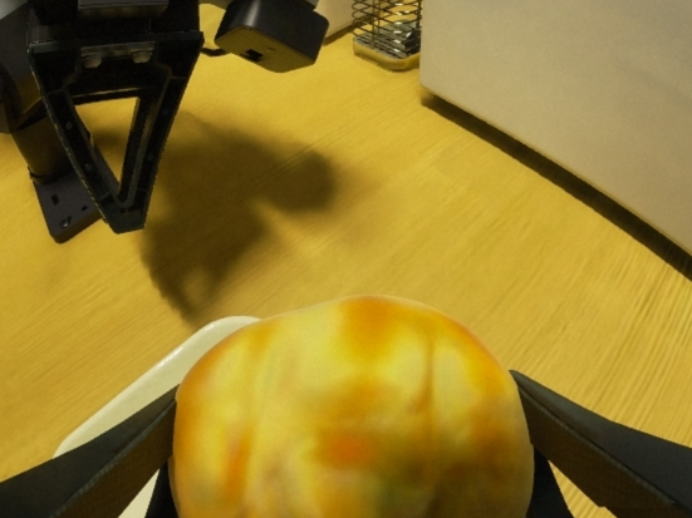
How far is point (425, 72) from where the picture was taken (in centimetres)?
33.0

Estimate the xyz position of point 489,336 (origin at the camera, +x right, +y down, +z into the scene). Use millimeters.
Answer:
(79, 44, 229)

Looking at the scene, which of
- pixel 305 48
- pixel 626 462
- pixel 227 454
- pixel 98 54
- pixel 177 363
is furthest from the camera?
pixel 177 363

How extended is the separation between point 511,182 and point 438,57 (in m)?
0.114

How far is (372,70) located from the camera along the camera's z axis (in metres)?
0.404

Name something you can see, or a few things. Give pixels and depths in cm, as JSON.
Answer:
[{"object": "silver wire basket", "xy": [367, 44], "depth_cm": 43.0}, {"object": "golden bun", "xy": [337, 483], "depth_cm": 6.1}]

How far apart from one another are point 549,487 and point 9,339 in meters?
0.315

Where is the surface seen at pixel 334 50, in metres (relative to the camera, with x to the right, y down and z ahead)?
(-0.013, -0.228, 0.435)

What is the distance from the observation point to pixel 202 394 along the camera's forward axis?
78mm

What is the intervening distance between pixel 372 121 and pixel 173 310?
8.69 inches

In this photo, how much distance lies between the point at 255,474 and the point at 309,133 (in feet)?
1.018

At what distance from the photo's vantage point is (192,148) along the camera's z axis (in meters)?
0.339

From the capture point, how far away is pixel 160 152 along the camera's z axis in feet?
0.511

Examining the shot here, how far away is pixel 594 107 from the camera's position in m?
0.229

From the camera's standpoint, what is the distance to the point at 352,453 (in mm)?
63

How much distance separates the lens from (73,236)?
284mm

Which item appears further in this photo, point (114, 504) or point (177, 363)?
point (177, 363)

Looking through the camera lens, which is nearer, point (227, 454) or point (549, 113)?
point (227, 454)
